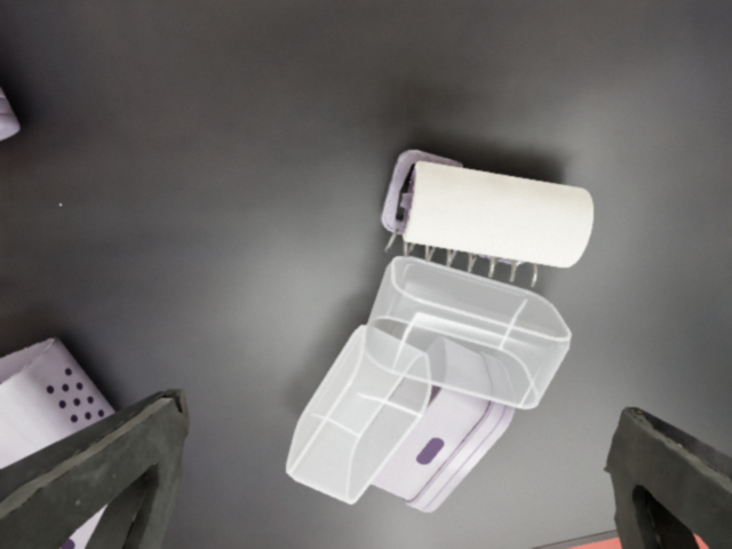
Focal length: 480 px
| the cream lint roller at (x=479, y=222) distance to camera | 165 millimetres |
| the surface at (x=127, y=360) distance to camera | 239 millimetres |
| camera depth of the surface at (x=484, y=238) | 168 millimetres |
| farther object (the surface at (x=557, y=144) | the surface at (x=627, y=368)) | The surface at (x=627, y=368) |
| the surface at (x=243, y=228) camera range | 207 millimetres |
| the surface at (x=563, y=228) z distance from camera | 165 millimetres |
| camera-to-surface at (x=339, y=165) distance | 194 millimetres |
